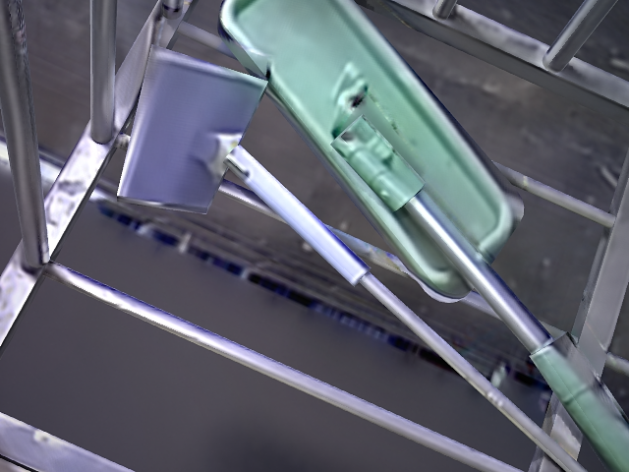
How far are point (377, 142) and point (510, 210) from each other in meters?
0.12

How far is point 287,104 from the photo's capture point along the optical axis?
0.82 meters

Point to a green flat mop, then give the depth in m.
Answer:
(447, 247), 0.793 m

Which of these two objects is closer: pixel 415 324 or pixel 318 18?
pixel 415 324

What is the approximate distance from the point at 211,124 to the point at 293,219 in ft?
0.32

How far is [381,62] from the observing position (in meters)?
0.85

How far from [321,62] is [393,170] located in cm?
11.7

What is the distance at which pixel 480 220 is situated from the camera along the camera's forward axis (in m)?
0.81

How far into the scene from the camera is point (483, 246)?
807mm

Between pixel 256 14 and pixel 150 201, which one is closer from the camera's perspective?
pixel 150 201

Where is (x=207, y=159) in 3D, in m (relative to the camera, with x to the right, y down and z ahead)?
(-0.080, -0.057, 0.799)

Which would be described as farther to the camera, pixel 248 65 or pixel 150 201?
pixel 248 65

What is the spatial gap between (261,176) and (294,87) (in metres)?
0.08

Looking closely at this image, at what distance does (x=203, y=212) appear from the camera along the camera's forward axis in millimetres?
796

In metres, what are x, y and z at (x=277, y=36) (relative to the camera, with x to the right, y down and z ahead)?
(-0.029, -0.157, 0.840)

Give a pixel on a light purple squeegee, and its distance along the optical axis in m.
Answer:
(199, 147), 0.801 m

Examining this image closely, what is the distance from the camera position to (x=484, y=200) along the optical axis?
822mm

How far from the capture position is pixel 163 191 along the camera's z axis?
78.6 cm

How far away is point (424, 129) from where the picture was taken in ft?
2.74
